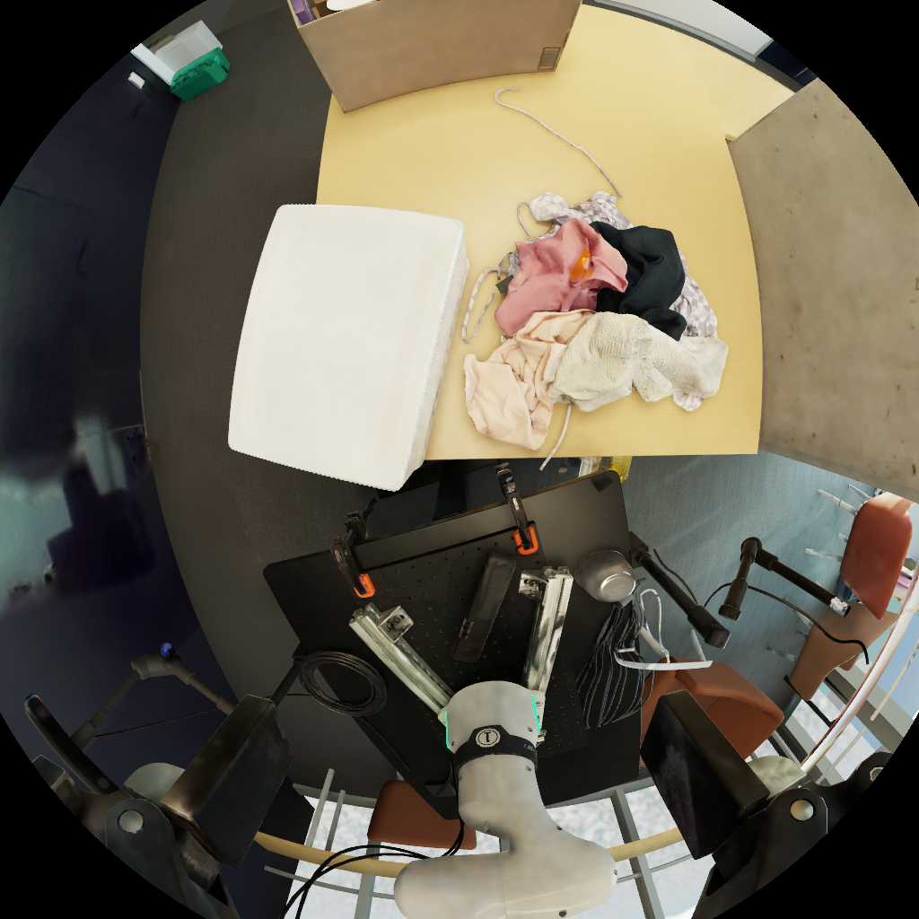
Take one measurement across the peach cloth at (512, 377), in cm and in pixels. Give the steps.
Real size ≈ 21.0 cm
Endpoints: (489, 437), (539, 312)
Size in the image = √((539 − 489)² + (437 − 312)²) = 135 px
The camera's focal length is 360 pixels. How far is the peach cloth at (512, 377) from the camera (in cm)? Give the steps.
Distance from the camera = focal length × real size / size in the image = 360 × 21.0 / 135 = 56.0 cm
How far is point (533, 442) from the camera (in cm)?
56.6
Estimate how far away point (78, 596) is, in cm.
80.2
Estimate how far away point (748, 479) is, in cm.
137.2
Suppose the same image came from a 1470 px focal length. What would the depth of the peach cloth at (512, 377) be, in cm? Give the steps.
Distance from the camera = focal length × real size / size in the image = 1470 × 21.0 / 135 = 228.7 cm
